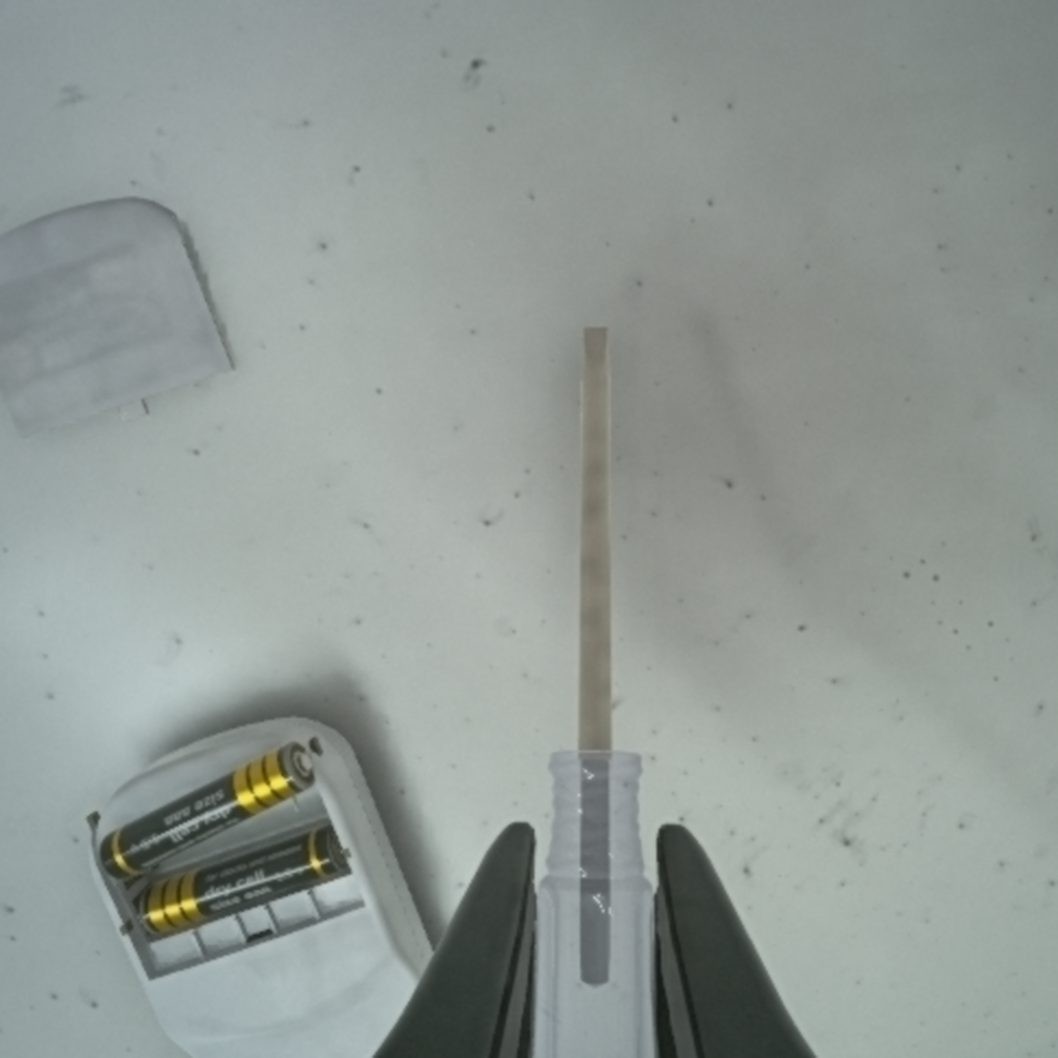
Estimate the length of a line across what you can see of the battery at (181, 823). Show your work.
Physical size ≈ 4.4 cm
Edge pixels: (102, 863), (309, 760)
Size in the image = √((309 - 102)² + (863 - 760)²) = 231 px
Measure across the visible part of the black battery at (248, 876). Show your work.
Physical size ≈ 4.3 cm
Edge pixels: (139, 914), (338, 845)
Size in the image = √((338 - 139)² + (914 - 845)²) = 211 px
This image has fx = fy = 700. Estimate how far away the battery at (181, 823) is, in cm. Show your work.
Depth = focal length · physical size / size in the image = 700 · 4.4 / 231 = 13.3 cm
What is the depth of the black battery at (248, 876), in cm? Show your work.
Depth = focal length · physical size / size in the image = 700 · 4.3 / 211 = 14.3 cm
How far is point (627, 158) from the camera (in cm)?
15.1
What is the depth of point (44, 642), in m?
0.16
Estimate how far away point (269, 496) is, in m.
0.15
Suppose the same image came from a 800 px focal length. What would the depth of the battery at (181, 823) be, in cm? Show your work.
Depth = focal length · physical size / size in the image = 800 · 4.4 / 231 = 15.2 cm
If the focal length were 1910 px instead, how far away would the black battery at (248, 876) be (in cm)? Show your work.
Depth = focal length · physical size / size in the image = 1910 · 4.3 / 211 = 38.9 cm
